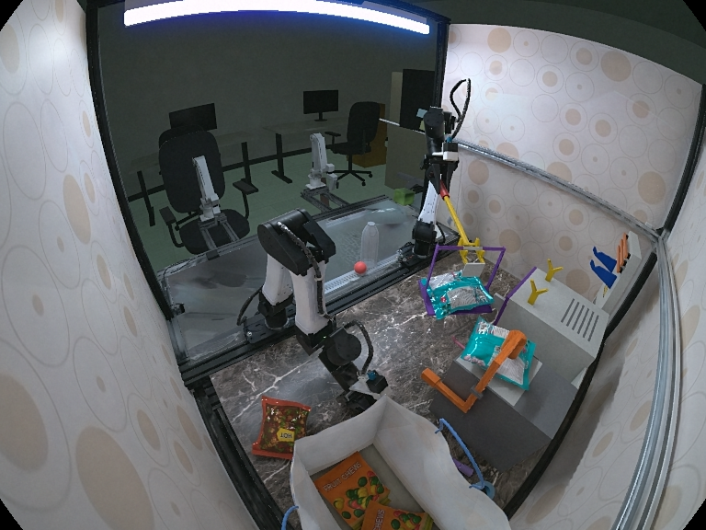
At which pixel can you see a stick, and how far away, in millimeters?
[445,198], 712 millimeters

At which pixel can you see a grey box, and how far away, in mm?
(557, 366), 520 mm

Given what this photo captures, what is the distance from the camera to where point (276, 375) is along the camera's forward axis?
0.699m

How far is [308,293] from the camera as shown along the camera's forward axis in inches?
21.21

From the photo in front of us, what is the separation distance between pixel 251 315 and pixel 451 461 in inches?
28.36

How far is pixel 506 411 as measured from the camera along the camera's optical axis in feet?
1.397

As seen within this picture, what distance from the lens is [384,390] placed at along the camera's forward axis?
54.2 cm

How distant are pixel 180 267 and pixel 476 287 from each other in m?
1.080

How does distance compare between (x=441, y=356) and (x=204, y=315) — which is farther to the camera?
(x=204, y=315)

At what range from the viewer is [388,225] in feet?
4.364

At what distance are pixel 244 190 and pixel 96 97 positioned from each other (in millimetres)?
1459

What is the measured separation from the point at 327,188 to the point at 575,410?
1555 mm

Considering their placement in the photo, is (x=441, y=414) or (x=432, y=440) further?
(x=441, y=414)

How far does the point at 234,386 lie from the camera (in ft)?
2.168

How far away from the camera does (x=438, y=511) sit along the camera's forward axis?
0.348m

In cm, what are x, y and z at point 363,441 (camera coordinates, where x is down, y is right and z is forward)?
(33.6, 2.0, 48.8)

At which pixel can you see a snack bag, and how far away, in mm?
(278, 437), 517 mm

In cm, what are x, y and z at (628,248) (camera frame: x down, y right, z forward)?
(-4.4, 75.9, 54.9)

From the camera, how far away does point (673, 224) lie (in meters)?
0.492

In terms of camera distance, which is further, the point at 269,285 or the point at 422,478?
the point at 269,285
